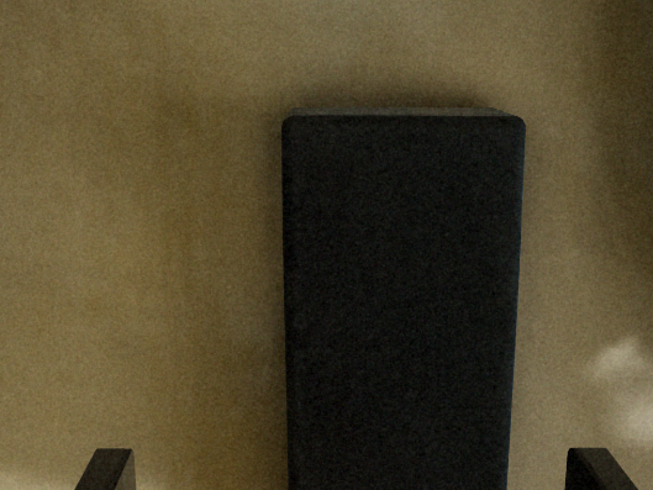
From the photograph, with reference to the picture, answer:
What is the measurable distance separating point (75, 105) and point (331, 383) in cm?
8.7

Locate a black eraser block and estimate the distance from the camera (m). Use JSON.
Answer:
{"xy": [420, 226], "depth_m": 0.168}

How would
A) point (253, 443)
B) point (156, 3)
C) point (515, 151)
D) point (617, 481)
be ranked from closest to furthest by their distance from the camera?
1. point (617, 481)
2. point (515, 151)
3. point (156, 3)
4. point (253, 443)

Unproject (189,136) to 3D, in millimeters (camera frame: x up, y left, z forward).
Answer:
(25, 32, 192)

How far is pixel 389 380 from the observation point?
17.5 cm

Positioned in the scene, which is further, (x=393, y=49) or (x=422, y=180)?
(x=393, y=49)

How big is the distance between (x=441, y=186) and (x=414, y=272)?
0.061ft

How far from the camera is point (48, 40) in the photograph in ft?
0.61

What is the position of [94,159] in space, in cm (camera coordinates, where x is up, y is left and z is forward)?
(2.0, 5.5, 19.3)

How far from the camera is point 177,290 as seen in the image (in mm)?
200

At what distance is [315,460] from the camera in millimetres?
179

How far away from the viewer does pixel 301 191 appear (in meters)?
0.17

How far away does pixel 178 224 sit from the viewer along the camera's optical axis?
19.7 centimetres

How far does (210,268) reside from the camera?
0.20 metres

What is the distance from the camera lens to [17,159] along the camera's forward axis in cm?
19.2

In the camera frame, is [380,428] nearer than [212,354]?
Yes

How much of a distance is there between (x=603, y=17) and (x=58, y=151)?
129 mm
